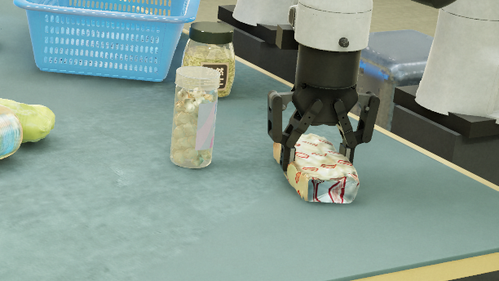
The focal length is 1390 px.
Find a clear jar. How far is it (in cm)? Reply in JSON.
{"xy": [189, 144], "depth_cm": 171.6}
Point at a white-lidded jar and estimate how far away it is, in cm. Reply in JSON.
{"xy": [6, 122], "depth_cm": 166.7}
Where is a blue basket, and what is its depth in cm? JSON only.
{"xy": [42, 25], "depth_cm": 202.5}
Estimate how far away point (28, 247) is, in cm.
146.6
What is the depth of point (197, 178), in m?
1.702
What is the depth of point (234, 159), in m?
1.777
